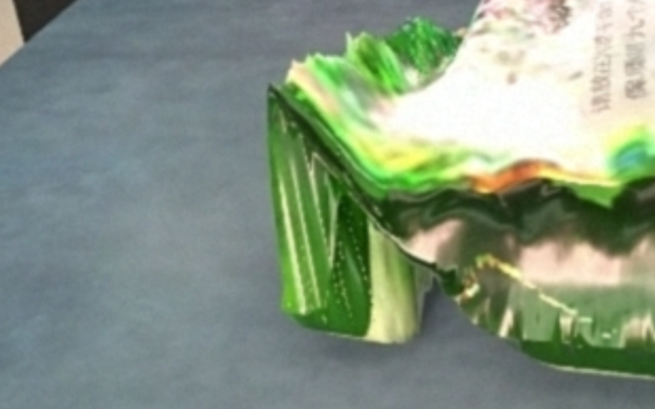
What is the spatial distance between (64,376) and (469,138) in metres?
0.099

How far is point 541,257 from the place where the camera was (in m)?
0.197

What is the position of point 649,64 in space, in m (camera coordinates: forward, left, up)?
(0.228, -0.070, 0.030)

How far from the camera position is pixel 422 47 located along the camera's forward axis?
0.901 feet

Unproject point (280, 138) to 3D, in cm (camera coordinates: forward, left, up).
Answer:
(21.6, 0.9, 1.3)

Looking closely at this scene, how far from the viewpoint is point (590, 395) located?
8.17 inches

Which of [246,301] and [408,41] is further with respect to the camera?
[408,41]

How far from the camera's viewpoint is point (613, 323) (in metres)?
0.194

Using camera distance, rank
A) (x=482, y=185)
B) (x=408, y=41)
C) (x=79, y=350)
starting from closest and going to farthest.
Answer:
1. (x=482, y=185)
2. (x=79, y=350)
3. (x=408, y=41)

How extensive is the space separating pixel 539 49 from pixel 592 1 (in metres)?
0.029

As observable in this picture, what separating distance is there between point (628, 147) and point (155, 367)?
10.8 centimetres

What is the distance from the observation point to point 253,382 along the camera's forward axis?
0.728 ft

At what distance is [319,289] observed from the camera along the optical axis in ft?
0.717

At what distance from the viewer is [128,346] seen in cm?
23.8

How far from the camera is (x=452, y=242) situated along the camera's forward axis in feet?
0.674

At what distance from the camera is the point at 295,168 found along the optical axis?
0.216 m

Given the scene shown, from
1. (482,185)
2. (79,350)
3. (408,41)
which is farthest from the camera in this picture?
(408,41)

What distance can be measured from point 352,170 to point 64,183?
0.122m

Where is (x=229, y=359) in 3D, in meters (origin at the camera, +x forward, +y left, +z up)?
(0.230, 0.021, -0.033)

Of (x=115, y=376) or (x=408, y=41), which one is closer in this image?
(x=115, y=376)

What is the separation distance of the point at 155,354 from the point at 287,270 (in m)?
0.037

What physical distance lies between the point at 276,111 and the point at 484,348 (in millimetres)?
66
